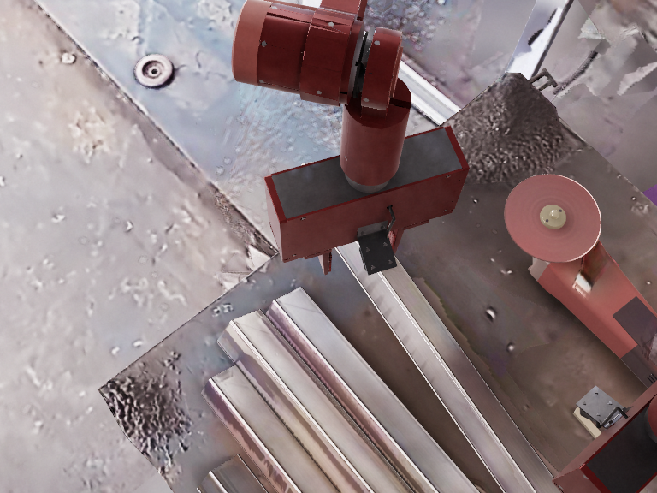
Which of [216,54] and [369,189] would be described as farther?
[216,54]

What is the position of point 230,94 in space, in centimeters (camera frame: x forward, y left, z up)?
(193.5, 23.5, 36.5)

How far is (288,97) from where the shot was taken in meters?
1.93

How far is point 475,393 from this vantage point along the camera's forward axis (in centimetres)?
85.7

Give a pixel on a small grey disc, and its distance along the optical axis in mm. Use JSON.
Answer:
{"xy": [164, 73], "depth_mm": 1945}

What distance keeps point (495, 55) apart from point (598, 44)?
0.27 metres

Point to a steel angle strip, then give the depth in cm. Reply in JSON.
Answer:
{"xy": [324, 438], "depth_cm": 82.8}

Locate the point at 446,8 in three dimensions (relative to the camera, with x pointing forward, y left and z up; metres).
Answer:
(2.027, -0.300, 0.605)

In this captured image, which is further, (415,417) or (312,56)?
(415,417)

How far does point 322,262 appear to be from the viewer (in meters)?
0.77

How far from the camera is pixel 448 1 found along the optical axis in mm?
2036

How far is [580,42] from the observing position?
6.511ft

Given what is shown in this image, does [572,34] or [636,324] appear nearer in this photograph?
[636,324]

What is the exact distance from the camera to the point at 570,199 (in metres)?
0.88

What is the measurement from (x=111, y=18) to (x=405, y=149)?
1577 millimetres

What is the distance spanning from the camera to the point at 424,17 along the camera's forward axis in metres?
2.02

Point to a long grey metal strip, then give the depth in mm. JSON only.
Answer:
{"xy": [457, 377], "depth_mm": 858}

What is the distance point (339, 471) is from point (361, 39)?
1.562 ft

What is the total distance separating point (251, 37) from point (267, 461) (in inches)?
19.22

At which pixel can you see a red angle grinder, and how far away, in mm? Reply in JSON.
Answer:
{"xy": [577, 263], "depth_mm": 869}

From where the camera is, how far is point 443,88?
193.6 centimetres
